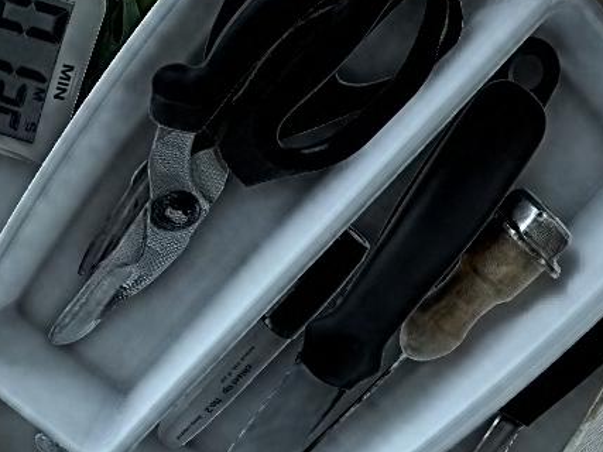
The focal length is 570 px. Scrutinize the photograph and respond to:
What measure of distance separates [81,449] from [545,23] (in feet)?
0.866

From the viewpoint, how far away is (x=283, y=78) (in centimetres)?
19.7

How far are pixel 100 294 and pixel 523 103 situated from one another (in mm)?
192

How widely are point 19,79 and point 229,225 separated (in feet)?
0.356

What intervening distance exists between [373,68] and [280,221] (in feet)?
0.247

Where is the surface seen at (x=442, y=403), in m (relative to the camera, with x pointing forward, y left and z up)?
(0.227, -0.061, -0.072)

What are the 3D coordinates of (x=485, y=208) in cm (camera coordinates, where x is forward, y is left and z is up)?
(20.0, -6.6, 0.8)

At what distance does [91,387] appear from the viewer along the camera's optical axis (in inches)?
10.19

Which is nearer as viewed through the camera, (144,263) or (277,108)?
(277,108)

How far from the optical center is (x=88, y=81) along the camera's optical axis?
0.220m

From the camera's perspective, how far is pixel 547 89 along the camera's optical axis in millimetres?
209

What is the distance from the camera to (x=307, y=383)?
22.1 centimetres

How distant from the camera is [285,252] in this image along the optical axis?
0.210 metres

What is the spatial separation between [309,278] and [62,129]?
11.9 centimetres

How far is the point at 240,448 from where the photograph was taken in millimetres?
226

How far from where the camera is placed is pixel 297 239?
209mm

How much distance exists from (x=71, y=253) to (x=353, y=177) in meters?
0.137

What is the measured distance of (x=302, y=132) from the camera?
0.744 feet

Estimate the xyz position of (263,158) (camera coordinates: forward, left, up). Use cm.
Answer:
(21.5, 1.4, 2.5)
